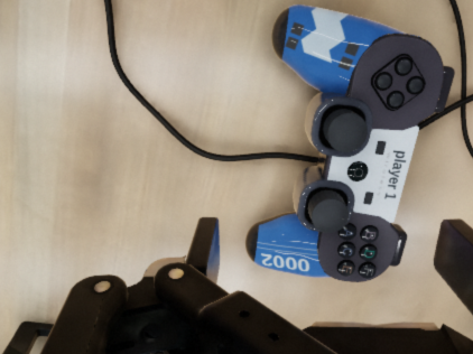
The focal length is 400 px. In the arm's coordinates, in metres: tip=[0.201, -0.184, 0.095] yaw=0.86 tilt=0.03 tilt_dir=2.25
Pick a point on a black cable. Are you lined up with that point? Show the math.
Black cable: pixel (252, 156)
Where the gripper would land: (297, 163)
Offset right in the image ≈ -0.028 m
Offset up in the image ≈ 0.006 m
Image right, in the arm's axes = (cos(yaw), sin(yaw)) = (cos(0.86), sin(0.86)) = (0.652, 0.758)
Image up, in the arm's axes = (-sin(yaw), cos(yaw)) = (-0.758, 0.652)
Move = offset right · image right + offset up · image up = -0.028 · (0.652, 0.758) + 0.006 · (-0.758, 0.652) = (-0.023, -0.017) m
Goal = tip + move = (0.201, -0.184) + (-0.023, -0.017) = (0.178, -0.201) m
Length of the move = √((-0.023)² + (-0.017)²) = 0.029 m
Lined up (within 0.02 m)? 0.029 ≥ 0.02, so no
